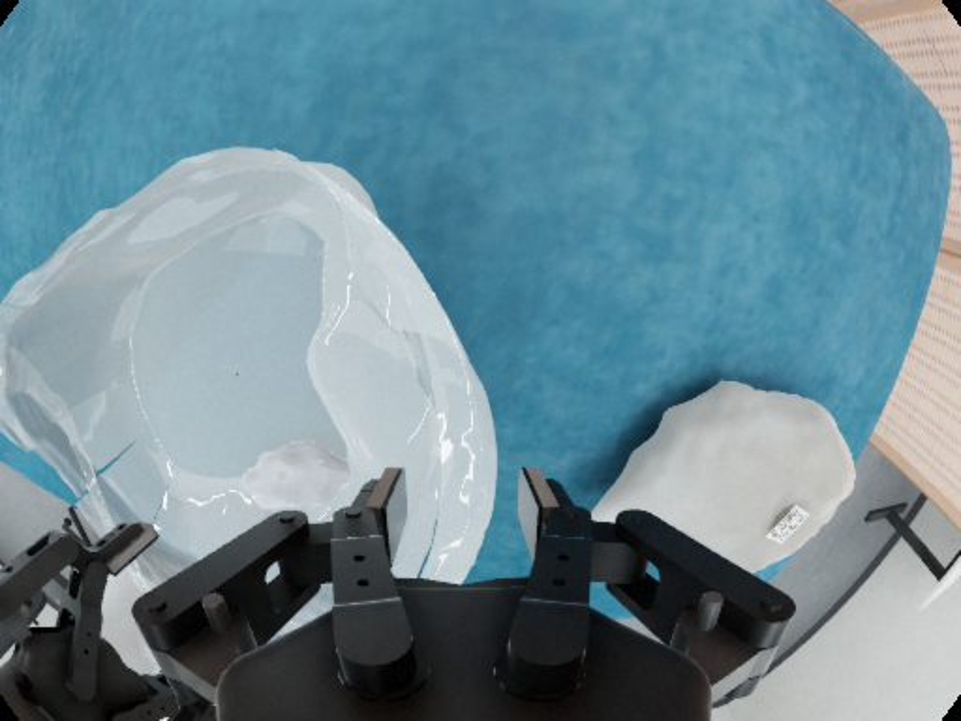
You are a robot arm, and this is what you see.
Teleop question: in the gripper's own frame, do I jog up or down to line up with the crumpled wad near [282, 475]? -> You'd move down.
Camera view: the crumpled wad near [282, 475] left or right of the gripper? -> I'd say left.
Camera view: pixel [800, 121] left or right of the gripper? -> I'd say right.
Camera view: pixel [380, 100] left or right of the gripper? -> I'd say left.
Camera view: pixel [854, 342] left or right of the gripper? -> I'd say right.
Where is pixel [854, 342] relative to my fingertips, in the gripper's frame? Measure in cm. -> It's 37.2 centimetres to the right, 5.4 centimetres up and 11.6 centimetres forward.
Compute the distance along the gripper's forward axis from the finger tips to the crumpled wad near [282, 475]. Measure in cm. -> 11.2 centimetres or so.
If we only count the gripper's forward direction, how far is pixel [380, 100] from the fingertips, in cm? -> Roughly 7.5 centimetres.
